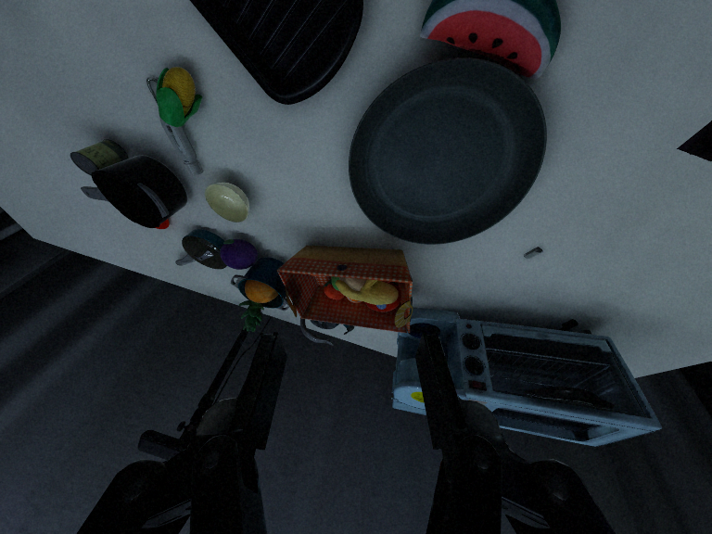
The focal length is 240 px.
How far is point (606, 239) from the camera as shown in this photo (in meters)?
0.389

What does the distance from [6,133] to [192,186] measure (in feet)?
1.250

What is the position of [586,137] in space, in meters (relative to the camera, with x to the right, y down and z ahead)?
(0.289, -0.162, 0.297)

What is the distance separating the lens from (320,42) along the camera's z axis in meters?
0.279

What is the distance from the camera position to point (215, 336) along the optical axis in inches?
45.17

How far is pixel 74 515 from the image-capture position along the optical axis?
735 millimetres

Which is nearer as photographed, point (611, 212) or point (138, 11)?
point (138, 11)

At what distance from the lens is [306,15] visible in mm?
264

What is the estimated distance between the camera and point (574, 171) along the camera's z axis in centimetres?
32.6

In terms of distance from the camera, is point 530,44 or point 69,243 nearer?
point 530,44

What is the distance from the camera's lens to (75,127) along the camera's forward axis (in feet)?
1.416

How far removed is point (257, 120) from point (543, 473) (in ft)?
1.488

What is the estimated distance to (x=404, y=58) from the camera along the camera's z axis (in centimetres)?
27.7

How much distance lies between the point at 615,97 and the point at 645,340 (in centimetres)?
59.3

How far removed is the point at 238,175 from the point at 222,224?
15.6 cm

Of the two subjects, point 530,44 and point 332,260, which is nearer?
point 530,44

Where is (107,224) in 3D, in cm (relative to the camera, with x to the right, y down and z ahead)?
(-66.1, -11.2, 63.0)
